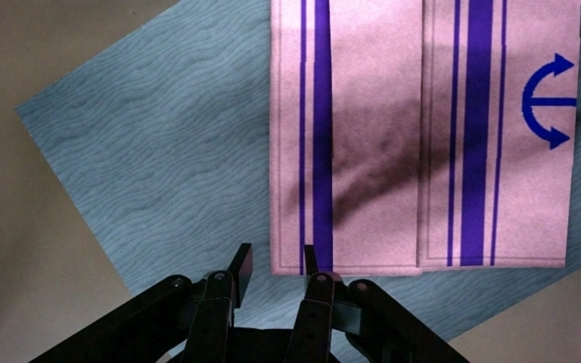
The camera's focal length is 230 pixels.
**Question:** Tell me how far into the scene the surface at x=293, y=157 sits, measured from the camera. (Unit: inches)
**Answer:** Looks like 7.4 in.

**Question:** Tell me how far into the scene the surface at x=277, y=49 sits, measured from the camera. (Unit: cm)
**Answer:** Roughly 18.5 cm.

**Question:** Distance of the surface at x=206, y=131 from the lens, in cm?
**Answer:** Looks like 19.3 cm.

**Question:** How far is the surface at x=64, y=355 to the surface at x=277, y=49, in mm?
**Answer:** approx 204 mm

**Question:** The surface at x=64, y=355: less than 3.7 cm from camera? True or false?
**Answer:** false

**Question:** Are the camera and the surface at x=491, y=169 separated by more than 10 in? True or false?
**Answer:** false

